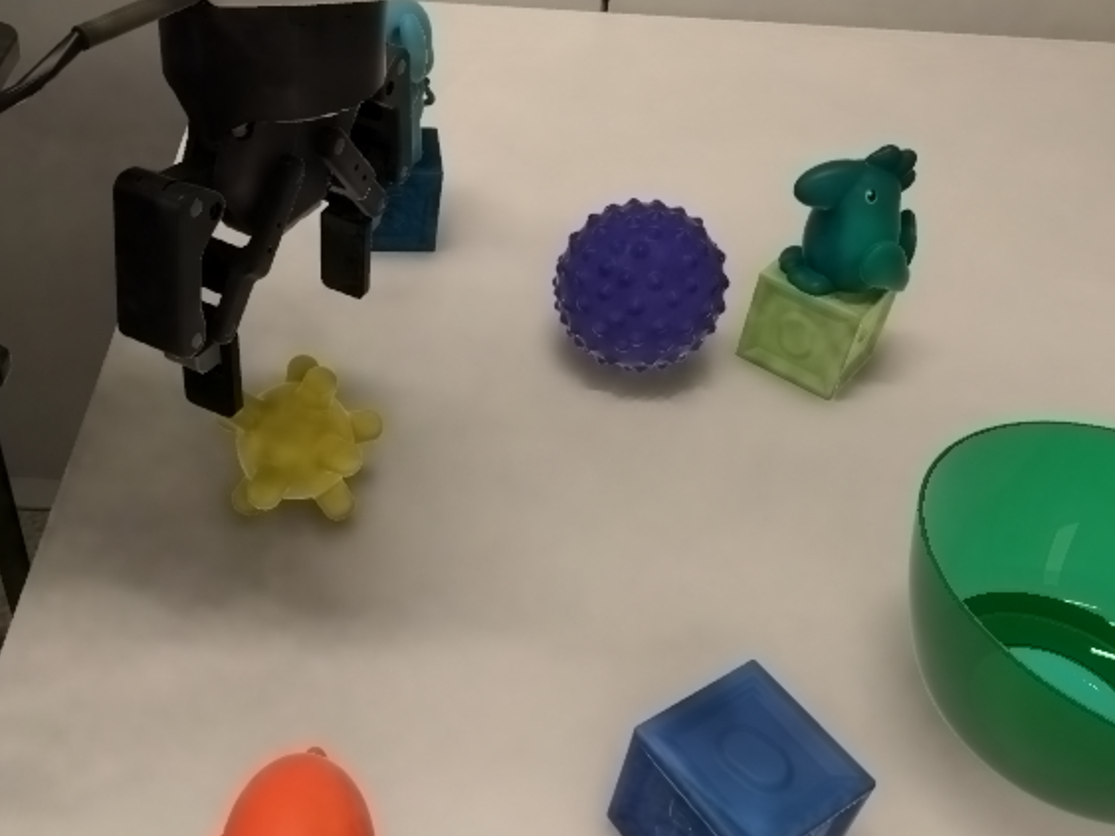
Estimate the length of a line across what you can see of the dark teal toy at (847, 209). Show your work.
Real size ~ 6.6 cm
Opposite edges: (847, 158), (847, 293)
Size in pixels = 293 - 158 = 135 px
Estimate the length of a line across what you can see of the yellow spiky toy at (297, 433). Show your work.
Real size ~ 6.4 cm
Opposite edges: (293, 498), (303, 354)
Size in pixels = sqrt((303 - 293)**2 + (498 - 354)**2) = 144 px
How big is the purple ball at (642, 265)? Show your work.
Real size ~ 8.4 cm
Opposite edges: (627, 370), (653, 200)
Size in pixels = sqrt((653 - 627)**2 + (370 - 200)**2) = 172 px
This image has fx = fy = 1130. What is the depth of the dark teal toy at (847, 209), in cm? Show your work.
Distance = focal length * real size / size in pixels = 1130 * 6.6 / 135 = 55.2 cm
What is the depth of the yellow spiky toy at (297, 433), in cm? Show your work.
Distance = focal length * real size / size in pixels = 1130 * 6.4 / 144 = 50.2 cm
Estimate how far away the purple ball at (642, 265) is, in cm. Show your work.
Distance = focal length * real size / size in pixels = 1130 * 8.4 / 172 = 55.2 cm
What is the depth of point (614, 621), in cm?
45.7
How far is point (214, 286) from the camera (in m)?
0.394
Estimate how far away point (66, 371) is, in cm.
123.2
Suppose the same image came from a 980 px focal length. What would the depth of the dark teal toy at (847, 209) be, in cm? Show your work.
Distance = focal length * real size / size in pixels = 980 * 6.6 / 135 = 47.9 cm
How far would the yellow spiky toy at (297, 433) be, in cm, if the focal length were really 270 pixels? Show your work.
Distance = focal length * real size / size in pixels = 270 * 6.4 / 144 = 12.0 cm
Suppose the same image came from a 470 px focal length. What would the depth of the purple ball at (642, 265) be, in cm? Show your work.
Distance = focal length * real size / size in pixels = 470 * 8.4 / 172 = 23.0 cm
